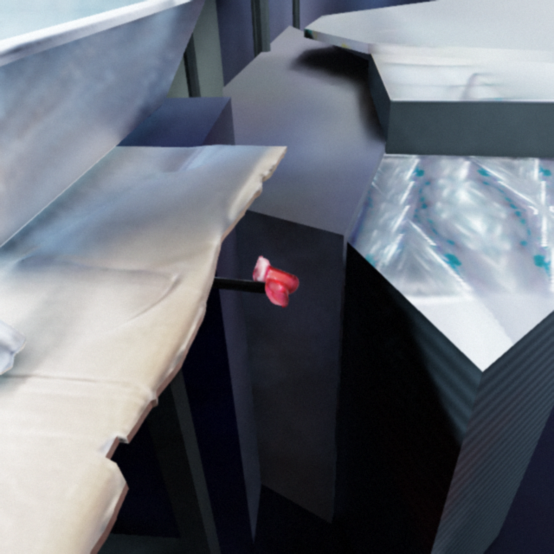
The range from the camera to the spot at (170,93) is 82 inches.
The segment joining the spot at (221,125) and the spot at (318,72) has a length of 30 inches.
The actual distance between the spot at (170,93) and the spot at (397,244) is close to 70 inches.
